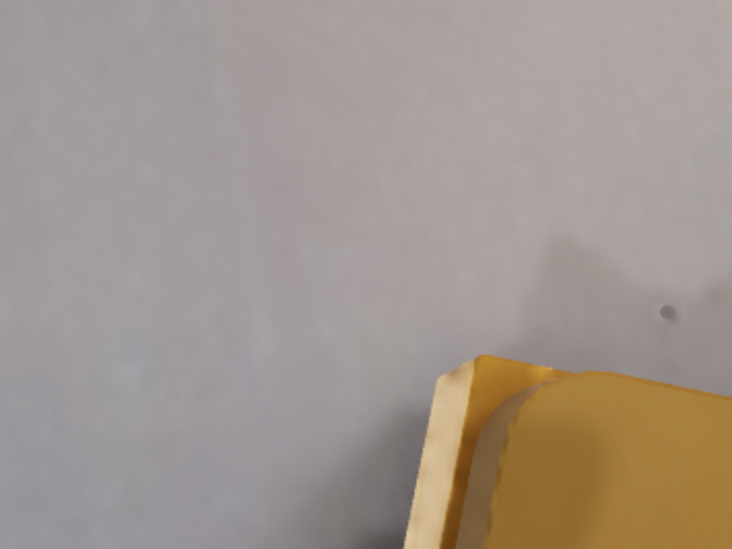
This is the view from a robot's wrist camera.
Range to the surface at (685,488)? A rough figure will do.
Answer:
The surface at (685,488) sits about 0.13m away.
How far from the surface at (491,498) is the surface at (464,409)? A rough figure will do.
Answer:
Close to 0.02m.
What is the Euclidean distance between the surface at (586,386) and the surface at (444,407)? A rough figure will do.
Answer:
Around 0.04m.
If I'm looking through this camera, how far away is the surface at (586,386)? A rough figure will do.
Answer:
The camera is 0.13m from the surface at (586,386).
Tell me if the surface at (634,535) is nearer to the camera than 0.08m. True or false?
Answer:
False
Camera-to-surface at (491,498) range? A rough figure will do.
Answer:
About 0.13m.
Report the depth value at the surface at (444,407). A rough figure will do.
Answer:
Roughly 0.18m from the viewpoint.
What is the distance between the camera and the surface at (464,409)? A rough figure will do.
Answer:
Maybe 0.15m.
